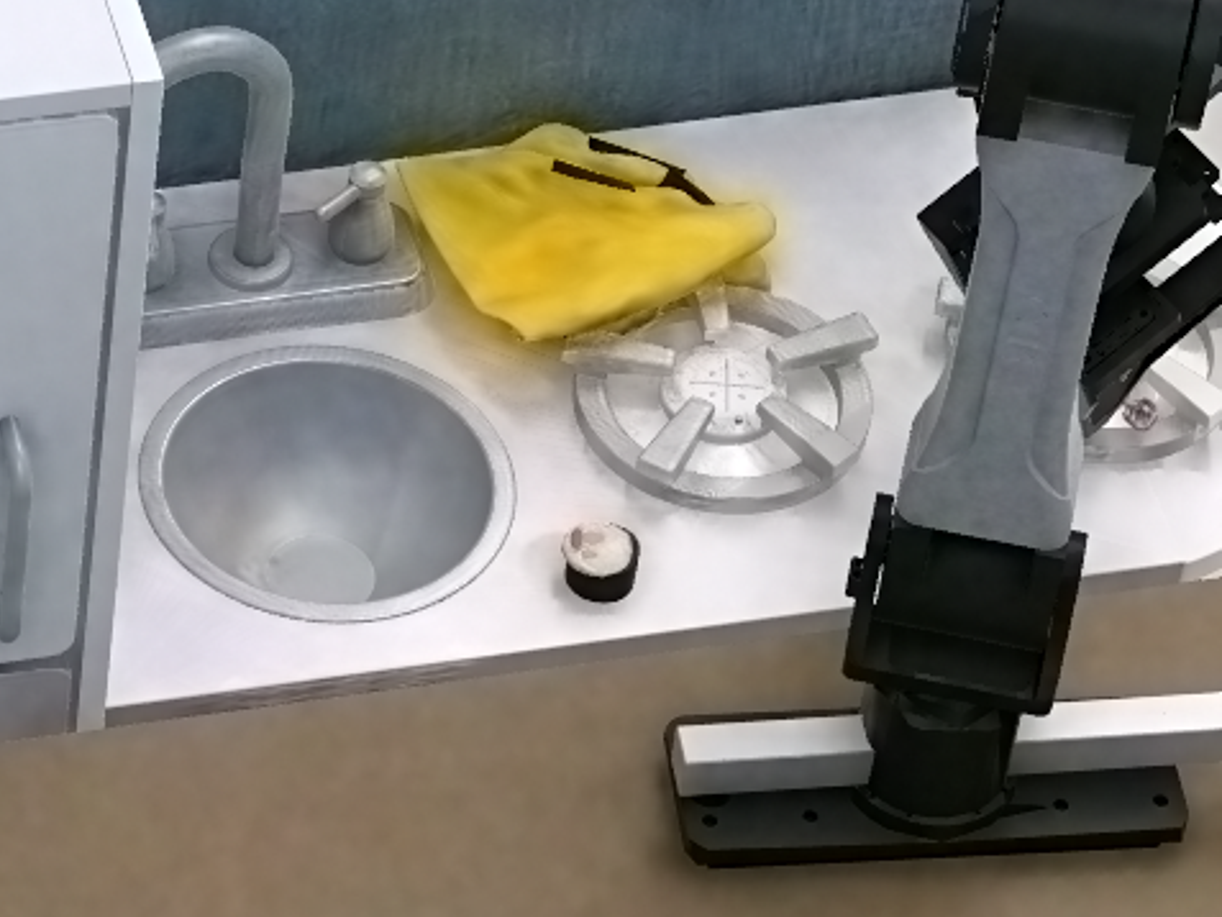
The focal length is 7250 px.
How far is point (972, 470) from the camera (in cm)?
272.3
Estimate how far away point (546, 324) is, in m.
3.126
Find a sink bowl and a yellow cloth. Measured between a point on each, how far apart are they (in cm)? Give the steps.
Sink bowl: at (234, 467), depth ≈ 315.5 cm
Yellow cloth: at (557, 234), depth ≈ 315.8 cm
Offset in the image plane ≈ 17.4 cm
Depth offset = 315.8 − 315.5 = 0.3 cm
Distance = √(offset in the image plane² + depth offset²) = √(17.4² + 0.3²) = 17.4 cm
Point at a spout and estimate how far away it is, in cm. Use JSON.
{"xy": [201, 57], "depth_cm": 304.2}
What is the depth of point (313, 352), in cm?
315.1
